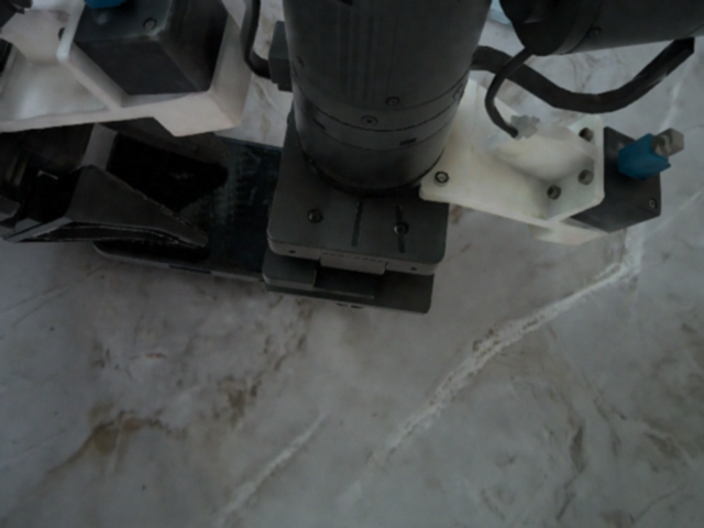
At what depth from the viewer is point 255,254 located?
30.3 cm

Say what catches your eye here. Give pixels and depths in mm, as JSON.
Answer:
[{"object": "black phone case", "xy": [135, 259], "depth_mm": 294}]

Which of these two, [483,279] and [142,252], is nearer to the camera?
[142,252]

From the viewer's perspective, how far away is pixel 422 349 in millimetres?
317

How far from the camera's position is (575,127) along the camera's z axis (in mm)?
243

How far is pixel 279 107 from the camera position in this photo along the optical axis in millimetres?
346

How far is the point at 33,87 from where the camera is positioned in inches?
7.89

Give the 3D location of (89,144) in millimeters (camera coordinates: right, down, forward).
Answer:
(-136, -62, 319)

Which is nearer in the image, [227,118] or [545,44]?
[545,44]

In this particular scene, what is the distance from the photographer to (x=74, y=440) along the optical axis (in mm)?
275

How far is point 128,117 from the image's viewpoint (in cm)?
19.5

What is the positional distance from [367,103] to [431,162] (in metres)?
0.053

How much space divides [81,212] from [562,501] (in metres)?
0.259

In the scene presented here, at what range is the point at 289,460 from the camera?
0.288 meters

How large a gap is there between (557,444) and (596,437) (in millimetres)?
23

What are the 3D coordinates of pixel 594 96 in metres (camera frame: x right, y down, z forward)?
(0.077, -0.053, 0.194)

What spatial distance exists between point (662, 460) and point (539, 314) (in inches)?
3.85

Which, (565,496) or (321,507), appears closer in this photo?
(321,507)
